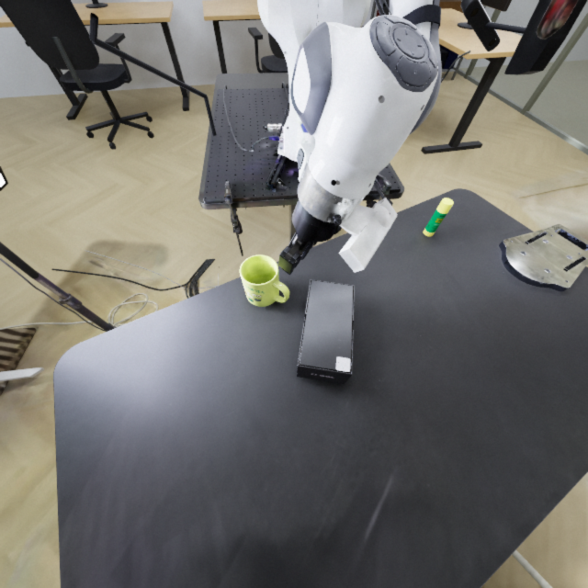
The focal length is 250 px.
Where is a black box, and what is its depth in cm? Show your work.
Pixel: (326, 320)
Edges: (305, 323), (351, 329)
Apparent span = √((351 − 305)² + (329 − 323)²) = 46 px
Actual span ≈ 9.3 cm
Distance = focal length × actual span ÷ apparent span = 250 × 9.3 ÷ 46 = 50.5 cm
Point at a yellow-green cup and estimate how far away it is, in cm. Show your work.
Pixel: (261, 295)
Edges: (255, 255), (271, 303)
Apparent span = √((271 − 255)² + (303 − 255)²) = 51 px
Actual span ≈ 12.1 cm
Distance = focal length × actual span ÷ apparent span = 250 × 12.1 ÷ 51 = 59.3 cm
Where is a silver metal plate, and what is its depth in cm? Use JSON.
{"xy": [537, 264], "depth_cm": 66.9}
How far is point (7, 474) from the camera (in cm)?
101.1
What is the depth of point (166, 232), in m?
1.772
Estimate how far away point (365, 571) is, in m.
0.366
